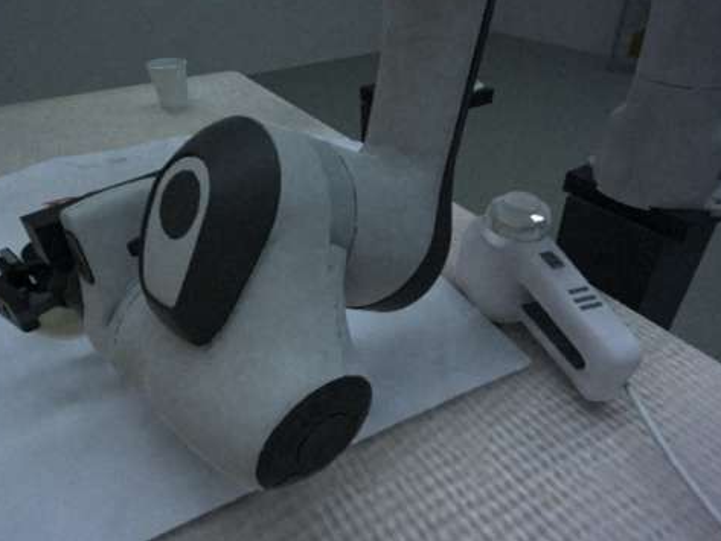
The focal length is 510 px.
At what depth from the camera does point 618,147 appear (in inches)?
24.69

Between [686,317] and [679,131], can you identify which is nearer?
[679,131]

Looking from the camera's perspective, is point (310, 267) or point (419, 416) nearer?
point (310, 267)

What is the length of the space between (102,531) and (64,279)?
0.171m

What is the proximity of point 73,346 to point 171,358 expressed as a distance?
0.262 meters

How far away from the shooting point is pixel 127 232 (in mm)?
295

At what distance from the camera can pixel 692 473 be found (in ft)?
1.151

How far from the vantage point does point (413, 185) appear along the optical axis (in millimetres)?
304

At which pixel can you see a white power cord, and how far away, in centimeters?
[677, 464], 32.2 centimeters

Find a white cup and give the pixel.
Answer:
[166,76]

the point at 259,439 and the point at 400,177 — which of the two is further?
the point at 400,177

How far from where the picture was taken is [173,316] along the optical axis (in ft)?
0.771

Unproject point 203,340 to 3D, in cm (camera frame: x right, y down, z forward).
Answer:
(-7.2, 3.2, 23.6)

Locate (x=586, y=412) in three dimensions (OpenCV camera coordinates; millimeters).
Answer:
(176, 111, 395)

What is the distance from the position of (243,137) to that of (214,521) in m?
0.247

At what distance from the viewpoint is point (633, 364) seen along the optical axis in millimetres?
355

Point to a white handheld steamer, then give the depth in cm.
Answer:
[569,311], 38.4 cm

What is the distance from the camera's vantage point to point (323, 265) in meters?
0.239

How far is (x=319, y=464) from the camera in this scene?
9.91 inches

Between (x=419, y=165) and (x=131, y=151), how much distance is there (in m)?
0.655
